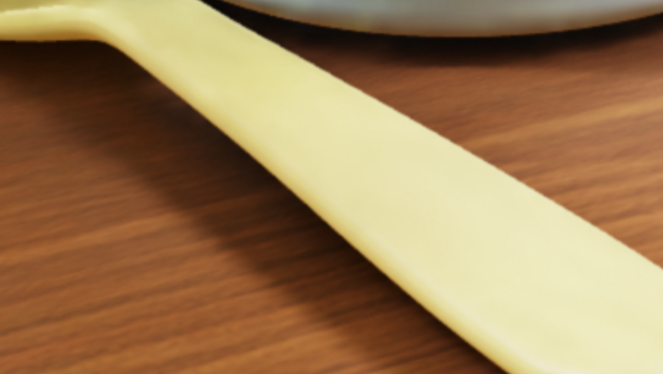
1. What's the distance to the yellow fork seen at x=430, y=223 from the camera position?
Its depth is about 0.317 m.
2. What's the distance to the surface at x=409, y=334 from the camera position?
Its depth is about 0.317 m.
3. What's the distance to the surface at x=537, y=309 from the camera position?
Its depth is about 0.303 m.
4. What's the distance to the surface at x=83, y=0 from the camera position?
Its depth is about 0.367 m.
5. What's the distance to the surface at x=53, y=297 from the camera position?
Its depth is about 0.326 m.
